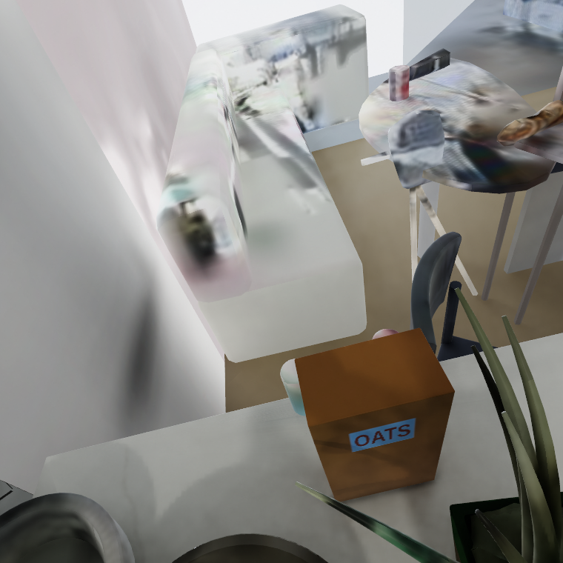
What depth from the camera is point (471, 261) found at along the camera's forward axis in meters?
1.877

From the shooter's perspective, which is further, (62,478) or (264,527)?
(62,478)

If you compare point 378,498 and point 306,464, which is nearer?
point 378,498

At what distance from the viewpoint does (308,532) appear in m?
0.424

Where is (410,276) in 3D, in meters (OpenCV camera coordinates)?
(0.671, -0.022, 1.893)

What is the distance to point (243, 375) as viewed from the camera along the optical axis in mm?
1680

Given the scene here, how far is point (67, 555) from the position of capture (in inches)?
16.07

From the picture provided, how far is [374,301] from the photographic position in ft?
5.989

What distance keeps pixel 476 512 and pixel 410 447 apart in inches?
8.38

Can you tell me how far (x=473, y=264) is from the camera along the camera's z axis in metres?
1.859

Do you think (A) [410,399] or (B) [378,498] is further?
(B) [378,498]

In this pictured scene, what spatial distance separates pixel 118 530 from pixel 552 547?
15.40 inches

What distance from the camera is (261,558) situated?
0.348 metres

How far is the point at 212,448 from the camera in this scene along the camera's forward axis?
52.0 cm

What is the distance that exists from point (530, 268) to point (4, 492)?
6.760 ft

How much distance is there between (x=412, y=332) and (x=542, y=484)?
165 mm

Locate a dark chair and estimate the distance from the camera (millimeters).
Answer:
(432, 275), 576 millimeters

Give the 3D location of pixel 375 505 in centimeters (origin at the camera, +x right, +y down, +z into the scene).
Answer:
(11.1, 26.4, 42.9)

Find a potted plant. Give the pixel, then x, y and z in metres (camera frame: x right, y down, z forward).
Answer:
(508, 543), at (0.098, 0.113, 0.157)
